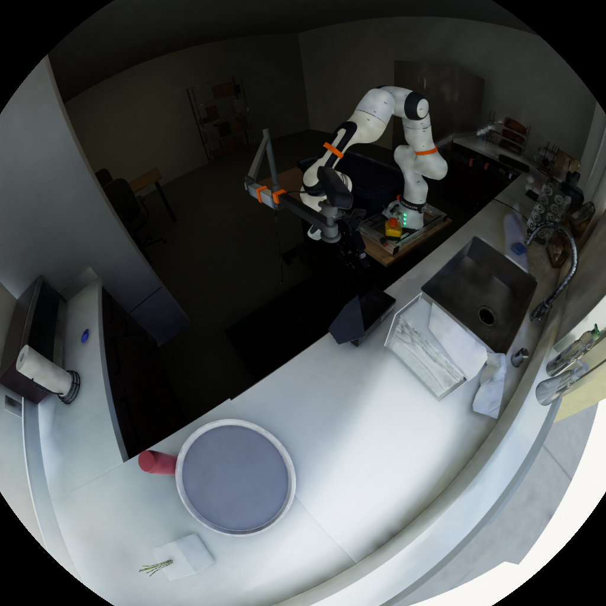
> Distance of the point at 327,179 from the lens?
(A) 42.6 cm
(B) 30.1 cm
(A)
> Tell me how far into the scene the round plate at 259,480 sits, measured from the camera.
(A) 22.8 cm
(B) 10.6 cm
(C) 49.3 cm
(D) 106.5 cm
(C)
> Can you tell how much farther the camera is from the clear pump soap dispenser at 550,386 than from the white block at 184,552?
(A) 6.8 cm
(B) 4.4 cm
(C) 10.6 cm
(A)
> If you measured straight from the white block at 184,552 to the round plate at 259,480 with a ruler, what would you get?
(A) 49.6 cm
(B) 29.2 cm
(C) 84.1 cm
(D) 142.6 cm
(B)
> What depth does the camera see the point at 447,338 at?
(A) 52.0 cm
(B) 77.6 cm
(A)
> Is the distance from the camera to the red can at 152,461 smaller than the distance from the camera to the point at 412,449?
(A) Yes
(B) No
(A)
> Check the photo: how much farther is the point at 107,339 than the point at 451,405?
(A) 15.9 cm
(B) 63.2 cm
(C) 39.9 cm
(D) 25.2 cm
(C)
